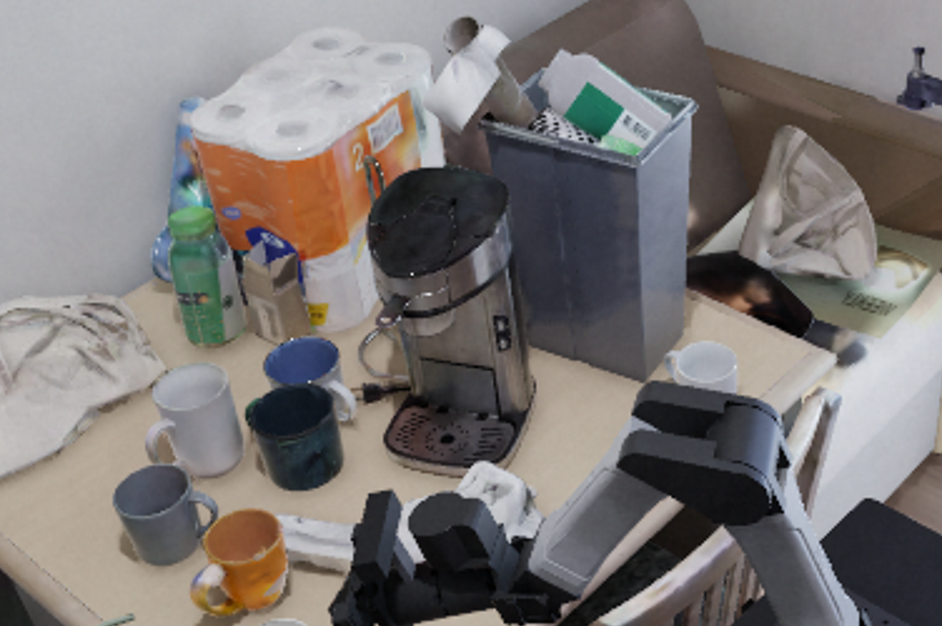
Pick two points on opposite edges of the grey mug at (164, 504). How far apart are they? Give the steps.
Physical span ≈ 11.7 cm
Opposite edges: (145, 466), (190, 555)
Apparent span = sqrt((190 - 145)^2 + (555 - 466)^2) = 100 px
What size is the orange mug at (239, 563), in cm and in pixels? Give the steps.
Physical span ≈ 11.0 cm
Opposite edges: (239, 511), (239, 610)
Apparent span = 610 - 511 = 99 px
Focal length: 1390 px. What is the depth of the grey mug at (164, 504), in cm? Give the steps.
Distance = focal length * physical span / apparent span = 1390 * 11.7 / 100 = 162.6 cm
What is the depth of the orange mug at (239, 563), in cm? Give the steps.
Distance = focal length * physical span / apparent span = 1390 * 11.0 / 99 = 154.4 cm
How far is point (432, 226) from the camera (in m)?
1.568
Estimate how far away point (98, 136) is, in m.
1.914
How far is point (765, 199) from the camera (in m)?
2.447
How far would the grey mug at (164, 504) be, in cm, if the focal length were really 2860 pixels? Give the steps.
Distance = focal length * physical span / apparent span = 2860 * 11.7 / 100 = 334.6 cm
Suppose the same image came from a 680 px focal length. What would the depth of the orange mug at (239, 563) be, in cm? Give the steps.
Distance = focal length * physical span / apparent span = 680 * 11.0 / 99 = 75.6 cm
